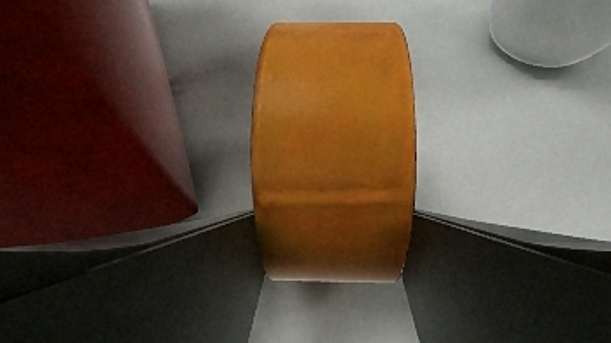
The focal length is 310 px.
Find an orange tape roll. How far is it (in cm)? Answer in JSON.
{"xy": [356, 149], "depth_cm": 7.5}
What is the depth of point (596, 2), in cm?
16.2
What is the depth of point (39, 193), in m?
0.104
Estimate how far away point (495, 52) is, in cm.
22.8
